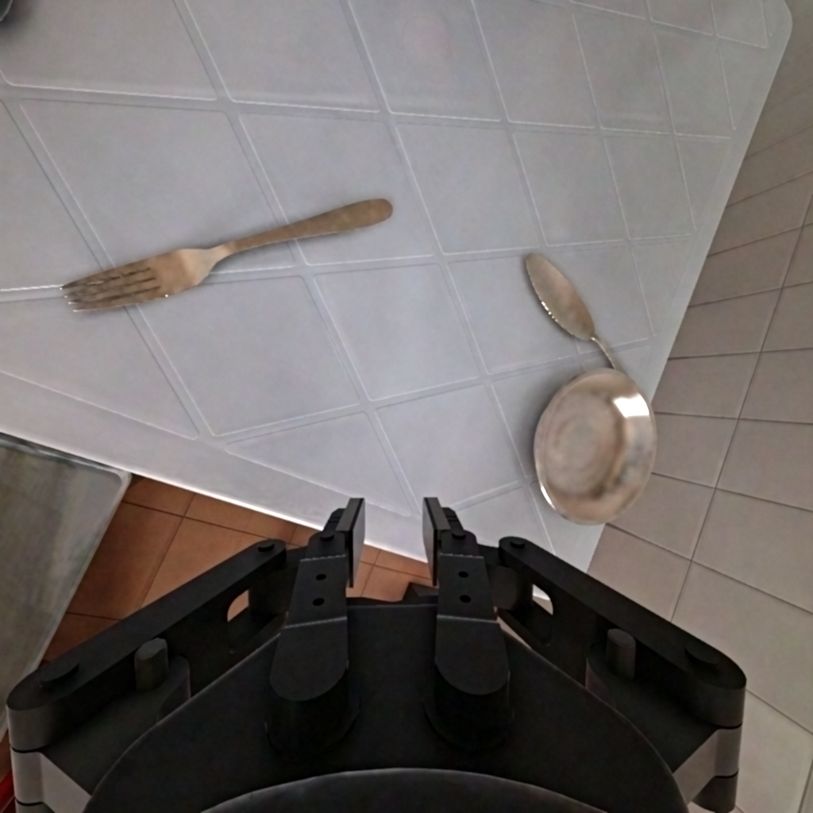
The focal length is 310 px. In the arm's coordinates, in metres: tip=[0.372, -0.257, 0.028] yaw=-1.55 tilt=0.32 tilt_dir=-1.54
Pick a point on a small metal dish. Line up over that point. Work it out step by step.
Small metal dish: at (583, 437)
Going straight down, the gripper lands at: (350, 465)
Error right in the picture ~ 0.242 m
Error up in the picture ~ 0.010 m
Picture right, in the arm's axes = (cos(yaw), sin(yaw)) = (cos(-1.55), sin(-1.55)) = (0.021, -1.000)
Picture up, in the arm's axes = (-sin(yaw), cos(yaw)) = (1.000, 0.021)
Move = error right * picture right + error up * picture up = 0.242 * (0.021, -1.000) + 0.010 * (1.000, 0.021) = (0.015, -0.242) m
Goal = tip + move = (0.372, -0.257) + (0.015, -0.242) = (0.387, -0.499) m
Length of the move = sqrt(0.015**2 + (-0.242)**2) = 0.242 m
Lined up already (within 0.02 m)? 0.242 >= 0.02, so no
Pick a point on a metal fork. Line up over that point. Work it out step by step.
Metal fork: at (163, 267)
Going straight down, the gripper lands at: (350, 465)
Error right in the picture ~ -0.119 m
Error up in the picture ~ 0.140 m
Picture right, in the arm's axes = (cos(yaw), sin(yaw)) = (cos(-1.55), sin(-1.55)) = (0.021, -1.000)
Picture up, in the arm's axes = (-sin(yaw), cos(yaw)) = (1.000, 0.021)
Move = error right * picture right + error up * picture up = -0.119 * (0.021, -1.000) + 0.140 * (1.000, 0.021) = (0.138, 0.122) m
Goal = tip + move = (0.372, -0.257) + (0.138, 0.122) = (0.510, -0.135) m
Length of the move = sqrt(0.138**2 + 0.122**2) = 0.184 m
Lined up already (within 0.02 m)? 0.184 >= 0.02, so no
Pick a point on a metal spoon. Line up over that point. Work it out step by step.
Metal spoon: at (547, 281)
Going straight down, the gripper lands at: (350, 465)
Error right in the picture ~ 0.189 m
Error up in the picture ~ 0.165 m
Picture right, in the arm's axes = (cos(yaw), sin(yaw)) = (cos(-1.55), sin(-1.55)) = (0.021, -1.000)
Picture up, in the arm's axes = (-sin(yaw), cos(yaw)) = (1.000, 0.021)
Move = error right * picture right + error up * picture up = 0.189 * (0.021, -1.000) + 0.165 * (1.000, 0.021) = (0.169, -0.186) m
Goal = tip + move = (0.372, -0.257) + (0.169, -0.186) = (0.541, -0.443) m
Length of the move = sqrt(0.169**2 + (-0.186)**2) = 0.251 m
Lined up already (within 0.02 m)? 0.251 >= 0.02, so no
